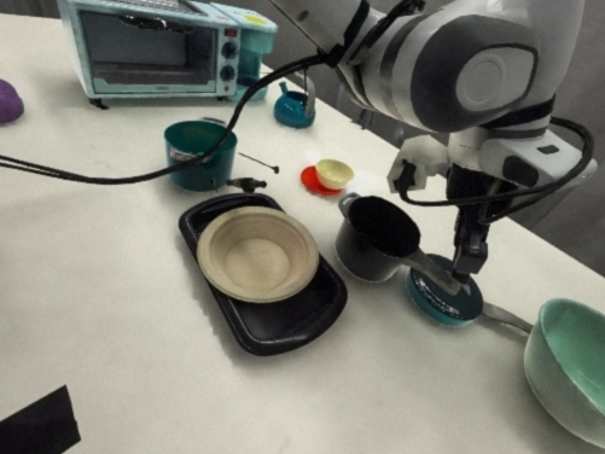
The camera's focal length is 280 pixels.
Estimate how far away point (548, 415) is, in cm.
34.3
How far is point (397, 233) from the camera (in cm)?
46.7
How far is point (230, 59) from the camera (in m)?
0.696
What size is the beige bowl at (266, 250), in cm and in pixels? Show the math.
Real size ~ 15.5 cm
Edge pixels: (197, 254), (318, 254)
Size in the image = 318 - 197 = 121 px
